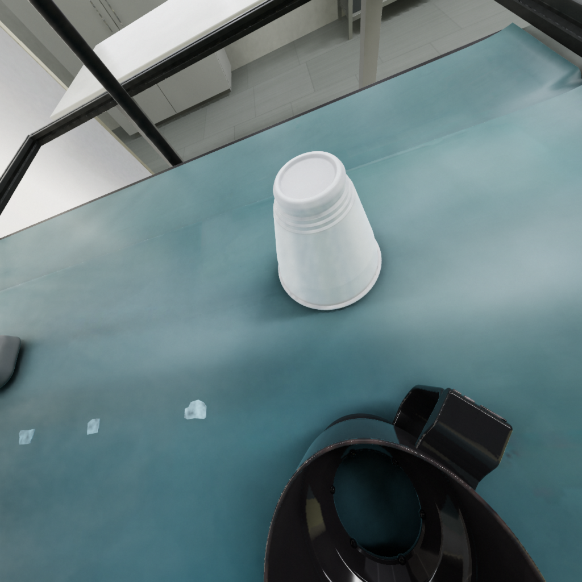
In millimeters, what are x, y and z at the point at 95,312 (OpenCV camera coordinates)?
(-214, 23, 216)

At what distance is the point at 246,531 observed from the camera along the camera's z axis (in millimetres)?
114

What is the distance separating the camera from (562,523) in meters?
0.085

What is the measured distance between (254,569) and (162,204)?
335mm

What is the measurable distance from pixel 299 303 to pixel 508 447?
134 mm

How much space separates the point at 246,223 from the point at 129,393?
18.4 centimetres

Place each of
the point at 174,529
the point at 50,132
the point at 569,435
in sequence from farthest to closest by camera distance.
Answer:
the point at 50,132, the point at 174,529, the point at 569,435

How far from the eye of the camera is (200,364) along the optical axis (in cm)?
16.0

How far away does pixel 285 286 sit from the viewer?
158mm

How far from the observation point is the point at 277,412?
0.432 ft

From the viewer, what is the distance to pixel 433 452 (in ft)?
0.208

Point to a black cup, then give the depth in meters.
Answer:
(458, 530), 0.077 meters

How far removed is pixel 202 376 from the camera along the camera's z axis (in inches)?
6.12

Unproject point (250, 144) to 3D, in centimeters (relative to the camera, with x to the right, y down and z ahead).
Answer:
(-5.1, -18.6, 24.9)

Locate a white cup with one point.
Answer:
(349,254)

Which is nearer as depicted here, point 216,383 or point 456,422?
point 456,422

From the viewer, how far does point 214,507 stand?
0.402ft

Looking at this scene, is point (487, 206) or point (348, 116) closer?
point (487, 206)

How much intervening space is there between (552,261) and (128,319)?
0.336m
